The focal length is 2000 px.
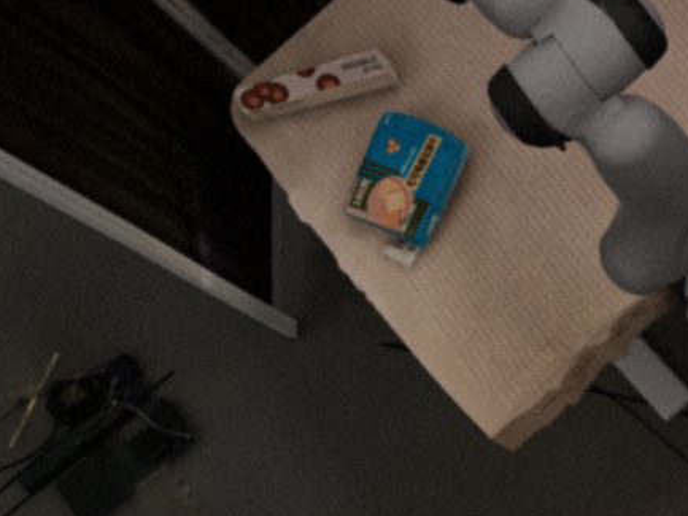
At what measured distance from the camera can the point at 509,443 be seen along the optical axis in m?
2.99

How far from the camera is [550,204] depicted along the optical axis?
9.794 ft

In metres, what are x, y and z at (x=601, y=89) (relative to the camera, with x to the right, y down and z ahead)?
(0.292, -0.191, 2.271)

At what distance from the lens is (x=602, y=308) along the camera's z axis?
291.5cm

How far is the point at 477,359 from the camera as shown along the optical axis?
2966mm

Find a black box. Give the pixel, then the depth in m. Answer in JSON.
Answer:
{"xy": [143, 454], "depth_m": 3.906}

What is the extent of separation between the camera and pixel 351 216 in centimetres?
306.3

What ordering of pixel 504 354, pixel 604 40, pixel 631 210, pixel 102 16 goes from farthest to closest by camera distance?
1. pixel 102 16
2. pixel 504 354
3. pixel 631 210
4. pixel 604 40

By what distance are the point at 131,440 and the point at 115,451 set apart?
0.131ft

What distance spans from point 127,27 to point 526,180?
743 millimetres

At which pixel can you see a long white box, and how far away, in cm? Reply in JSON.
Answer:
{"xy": [329, 73], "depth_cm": 312.2}

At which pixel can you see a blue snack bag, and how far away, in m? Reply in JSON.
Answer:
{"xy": [413, 181], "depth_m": 3.021}

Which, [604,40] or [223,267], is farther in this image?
[223,267]

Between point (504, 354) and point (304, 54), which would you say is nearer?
point (504, 354)

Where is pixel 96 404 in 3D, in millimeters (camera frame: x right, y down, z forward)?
(-500, 295, 4017)

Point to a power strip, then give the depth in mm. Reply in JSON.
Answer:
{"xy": [29, 481], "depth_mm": 3997}

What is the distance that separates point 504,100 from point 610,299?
70.5cm

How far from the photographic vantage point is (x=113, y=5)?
10.654 feet

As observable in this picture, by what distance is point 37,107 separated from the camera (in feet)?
9.90

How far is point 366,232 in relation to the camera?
3086 mm

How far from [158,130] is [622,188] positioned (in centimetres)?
125.2
